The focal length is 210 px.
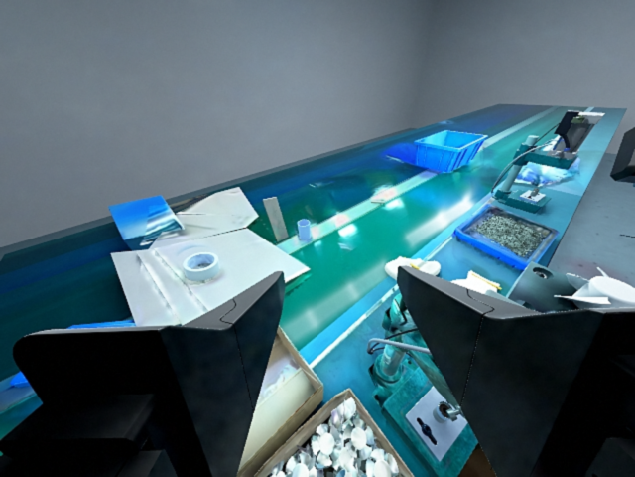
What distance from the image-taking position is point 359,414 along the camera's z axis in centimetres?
35.7

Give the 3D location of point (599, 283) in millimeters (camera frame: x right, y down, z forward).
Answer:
(198, 32, 145)

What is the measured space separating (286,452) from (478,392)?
1.305ft

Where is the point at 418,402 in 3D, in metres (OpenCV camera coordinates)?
(0.176, 0.286, 0.362)

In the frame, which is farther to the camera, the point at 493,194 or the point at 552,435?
the point at 493,194

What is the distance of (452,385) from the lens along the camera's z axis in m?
0.071

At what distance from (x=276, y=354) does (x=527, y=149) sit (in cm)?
120.6

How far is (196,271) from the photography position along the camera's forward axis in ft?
1.815

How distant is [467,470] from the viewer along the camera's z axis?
639mm

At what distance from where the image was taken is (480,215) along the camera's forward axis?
0.861 m

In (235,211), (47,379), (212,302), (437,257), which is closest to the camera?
(47,379)

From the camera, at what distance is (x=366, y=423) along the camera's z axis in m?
0.346

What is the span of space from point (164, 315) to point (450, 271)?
0.810m

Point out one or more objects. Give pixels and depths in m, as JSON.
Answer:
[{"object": "blue bin", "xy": [428, 151], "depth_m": 1.309}, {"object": "boxed fan rotor", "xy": [333, 450], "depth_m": 0.311}]

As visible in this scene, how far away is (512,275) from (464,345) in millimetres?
796

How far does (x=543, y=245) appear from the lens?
679mm

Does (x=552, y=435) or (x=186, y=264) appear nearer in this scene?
(x=552, y=435)

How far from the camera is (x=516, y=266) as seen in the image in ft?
2.095
